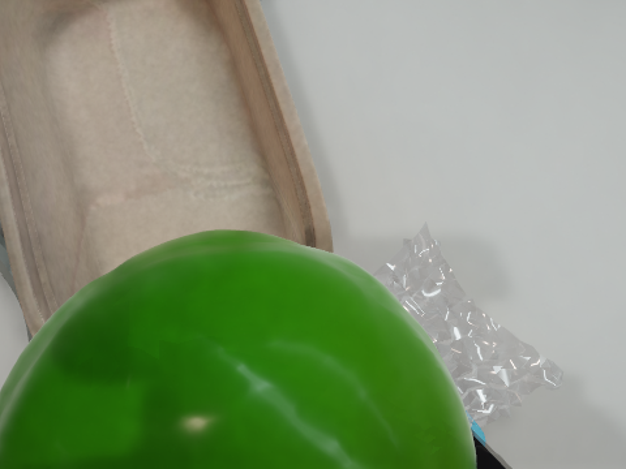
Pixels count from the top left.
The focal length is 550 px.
Measured in 3D, the distance from point (x=517, y=21) to point (x=344, y=223) is 4.9 inches.
Measured in 3D, the distance from point (x=575, y=145) to point (x=483, y=249) is 2.5 inches.
Measured in 3D, the distance from point (x=291, y=413) to point (x=599, y=7) is 10.5 inches.
The depth of point (x=483, y=249) is 9.4 inches.
Looking through the camera, point (x=575, y=145) is about 9.7 inches away.
